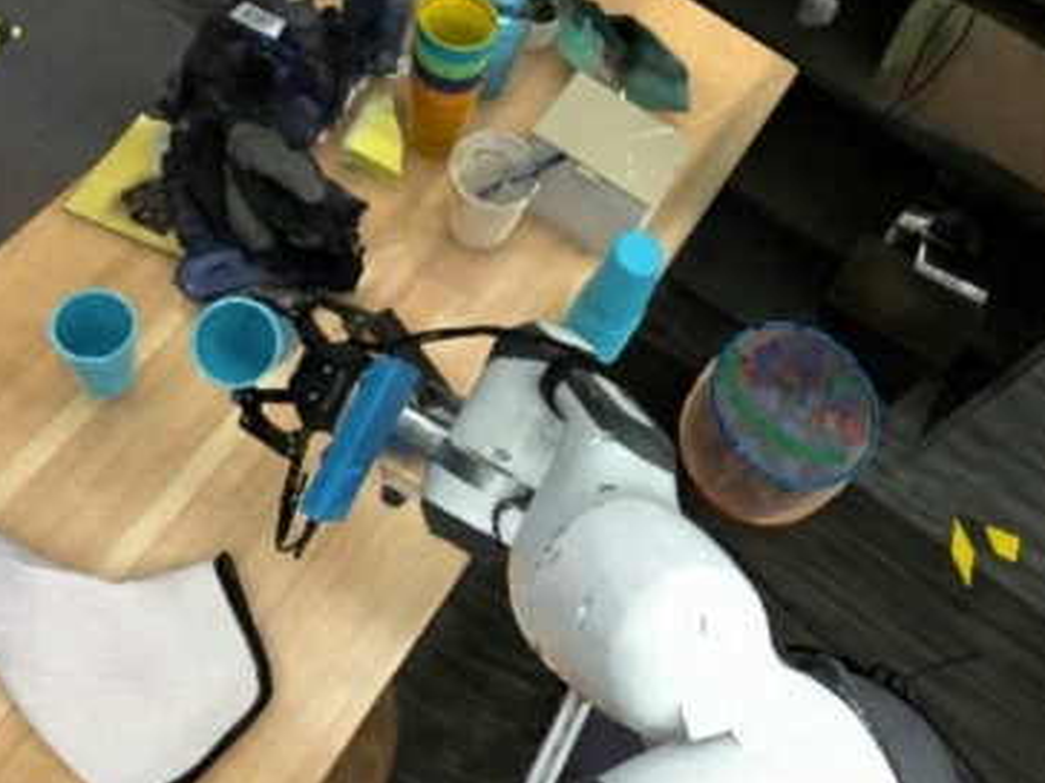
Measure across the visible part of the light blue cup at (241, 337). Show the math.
Real size ~ 7.9 cm
Edge pixels: (199, 370), (273, 313)
Apparent size = sqrt((273 - 199)**2 + (370 - 313)**2) = 93 px
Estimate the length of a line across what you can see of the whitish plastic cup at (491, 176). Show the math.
Real size ~ 13.2 cm
Edge pixels: (452, 229), (519, 141)
Apparent size = sqrt((519 - 452)**2 + (229 - 141)**2) = 111 px
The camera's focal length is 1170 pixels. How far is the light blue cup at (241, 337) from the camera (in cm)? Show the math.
Distance = focal length * real size / apparent size = 1170 * 7.9 / 93 = 99.4 cm
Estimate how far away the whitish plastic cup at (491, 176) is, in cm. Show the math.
Distance = focal length * real size / apparent size = 1170 * 13.2 / 111 = 139.1 cm
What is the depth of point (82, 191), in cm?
128.3
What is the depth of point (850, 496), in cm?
252.8
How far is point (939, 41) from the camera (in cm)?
193.4
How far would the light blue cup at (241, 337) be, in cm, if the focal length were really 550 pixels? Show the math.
Distance = focal length * real size / apparent size = 550 * 7.9 / 93 = 46.7 cm
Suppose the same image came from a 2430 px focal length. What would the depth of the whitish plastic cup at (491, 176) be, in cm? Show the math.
Distance = focal length * real size / apparent size = 2430 * 13.2 / 111 = 289.0 cm
